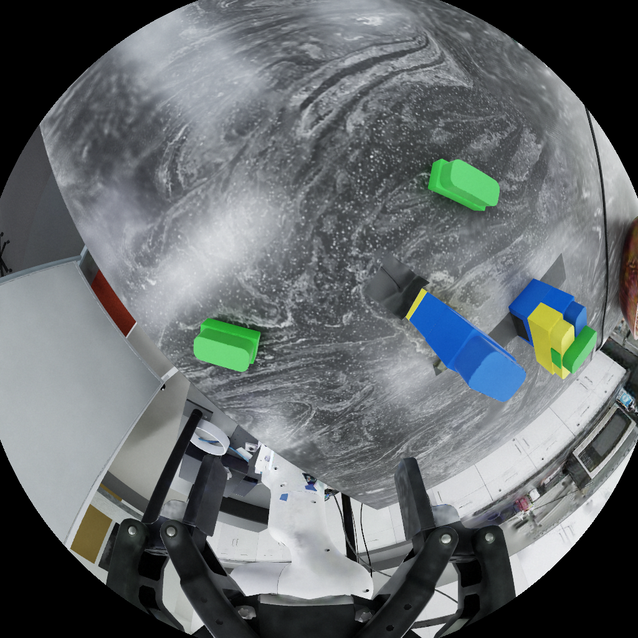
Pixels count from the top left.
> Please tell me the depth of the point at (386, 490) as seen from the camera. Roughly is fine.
about 0.40 m
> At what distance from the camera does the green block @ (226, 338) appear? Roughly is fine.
about 0.22 m
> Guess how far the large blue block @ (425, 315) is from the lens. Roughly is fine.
about 0.18 m
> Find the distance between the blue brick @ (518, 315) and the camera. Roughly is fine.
about 0.23 m
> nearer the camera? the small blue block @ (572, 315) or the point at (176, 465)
the small blue block @ (572, 315)
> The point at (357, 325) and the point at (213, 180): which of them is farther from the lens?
the point at (357, 325)
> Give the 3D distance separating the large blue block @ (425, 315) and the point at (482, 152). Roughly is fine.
about 0.20 m
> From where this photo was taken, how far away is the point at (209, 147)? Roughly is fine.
about 0.17 m
